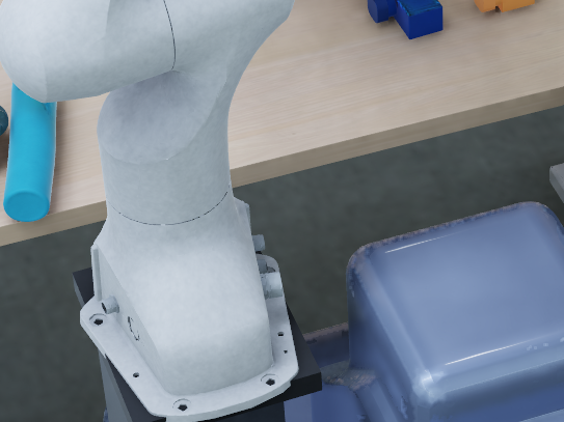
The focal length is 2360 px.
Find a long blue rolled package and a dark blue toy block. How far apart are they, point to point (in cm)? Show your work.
Long blue rolled package: at (18, 191), depth: about 223.3 cm
Dark blue toy block: at (422, 5), depth: about 242.4 cm
Gap in the image plane: about 43.7 cm
Depth gap = 242.4 - 223.3 = 19.1 cm
Distance = sqrt(gap in the image plane^2 + depth gap^2) = sqrt(43.7^2 + 19.1^2) = 47.7 cm
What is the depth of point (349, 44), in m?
2.435
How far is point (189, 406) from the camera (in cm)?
203.4
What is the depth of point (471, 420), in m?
2.057
